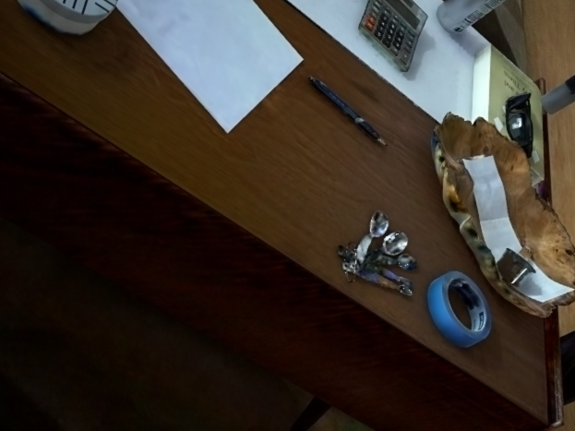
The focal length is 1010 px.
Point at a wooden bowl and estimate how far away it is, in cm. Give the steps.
Location: (530, 211)
Endpoints: (450, 111), (554, 309)
Span in the image = √((554 − 450)² + (309 − 111)²) = 224 px
Actual span ≈ 31.0 cm
Depth = focal length × actual span ÷ span in the image = 1010 × 31.0 ÷ 224 = 139.8 cm
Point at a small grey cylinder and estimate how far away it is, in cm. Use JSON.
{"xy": [553, 102], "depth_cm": 144.8}
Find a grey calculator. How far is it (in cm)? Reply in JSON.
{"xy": [393, 38], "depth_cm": 147.6}
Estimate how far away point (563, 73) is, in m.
2.994
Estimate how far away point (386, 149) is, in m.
1.356
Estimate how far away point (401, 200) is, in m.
1.326
